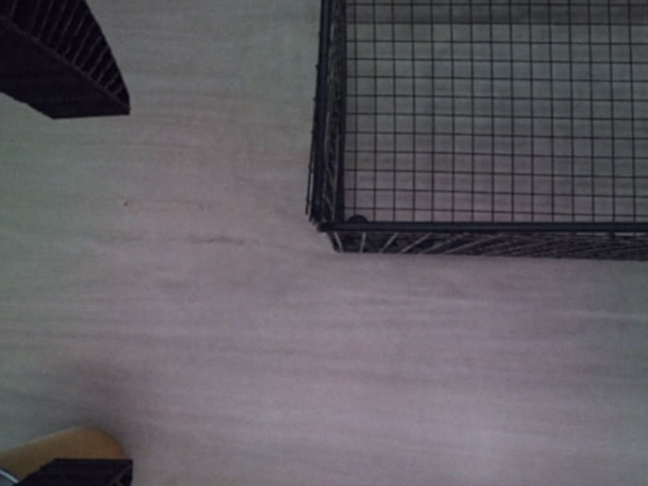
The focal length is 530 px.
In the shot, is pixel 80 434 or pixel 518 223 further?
pixel 80 434

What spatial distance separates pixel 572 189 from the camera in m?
0.341

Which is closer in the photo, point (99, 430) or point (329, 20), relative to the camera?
point (329, 20)

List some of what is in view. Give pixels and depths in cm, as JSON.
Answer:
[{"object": "black wire basket", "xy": [357, 231], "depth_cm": 19.4}]

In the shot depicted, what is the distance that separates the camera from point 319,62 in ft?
0.652

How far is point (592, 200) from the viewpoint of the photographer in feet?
1.113

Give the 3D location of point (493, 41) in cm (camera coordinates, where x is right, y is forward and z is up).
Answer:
(11.2, 35.0, 13.3)

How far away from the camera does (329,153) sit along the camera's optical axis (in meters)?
0.266

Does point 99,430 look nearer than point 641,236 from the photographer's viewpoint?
No

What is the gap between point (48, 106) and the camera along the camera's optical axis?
15.7cm

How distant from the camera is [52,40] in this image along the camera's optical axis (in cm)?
12.9

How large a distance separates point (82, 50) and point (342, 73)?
0.231 metres

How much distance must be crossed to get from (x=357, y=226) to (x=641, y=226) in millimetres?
100

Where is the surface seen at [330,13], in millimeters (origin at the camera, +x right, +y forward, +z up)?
(2, 200, 86)

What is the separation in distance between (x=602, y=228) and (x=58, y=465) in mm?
193

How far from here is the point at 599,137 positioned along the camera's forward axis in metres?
0.342

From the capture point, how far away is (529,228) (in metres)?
0.188

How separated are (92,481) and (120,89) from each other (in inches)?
4.45
